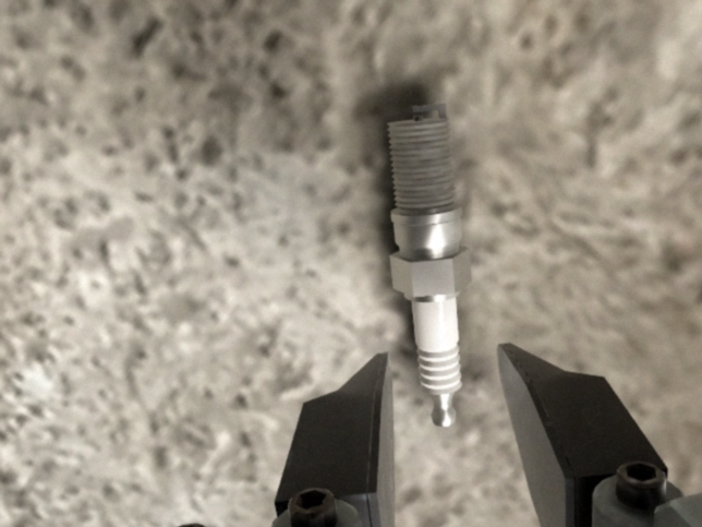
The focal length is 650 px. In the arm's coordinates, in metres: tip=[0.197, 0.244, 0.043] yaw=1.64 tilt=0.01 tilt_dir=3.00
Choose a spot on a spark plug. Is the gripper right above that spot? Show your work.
Spark plug: pixel (430, 284)
Spot straight below the gripper: (440, 336)
Offset right in the picture ≈ -0.002 m
Offset up in the picture ≈ 0.013 m
Picture right, in the arm's axes = (cos(yaw), sin(yaw)) = (cos(1.64), sin(1.64)) = (-0.069, 0.998)
Picture up, in the arm's axes = (-sin(yaw), cos(yaw)) = (-0.998, -0.069)
Move = offset right · picture right + offset up · picture up = -0.002 · (-0.069, 0.998) + 0.013 · (-0.998, -0.069) = (-0.013, -0.003) m
Goal = tip + move = (0.197, 0.244) + (-0.013, -0.003) = (0.184, 0.241) m
Distance to move = √((-0.013)² + (-0.003)²) = 0.013 m
Lined up (within 0.02 m)? 0.013 < 0.02, so yes
